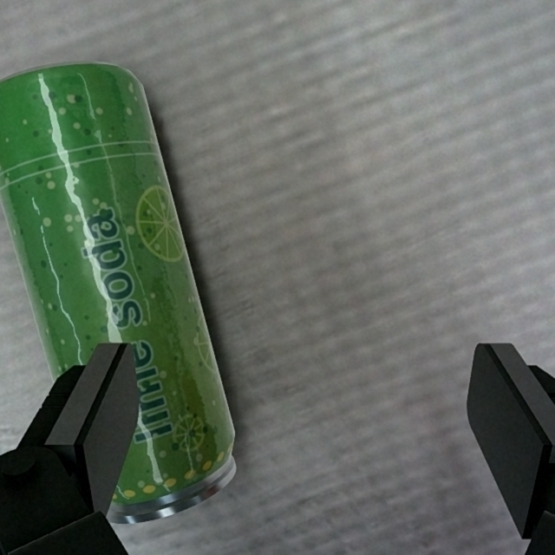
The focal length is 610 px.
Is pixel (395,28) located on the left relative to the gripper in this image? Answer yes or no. No.
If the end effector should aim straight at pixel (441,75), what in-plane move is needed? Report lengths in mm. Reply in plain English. The offset is 57mm to the right and 53mm up.
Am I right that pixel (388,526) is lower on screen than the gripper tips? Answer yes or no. Yes.
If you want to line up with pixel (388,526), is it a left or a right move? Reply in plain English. Should be right.
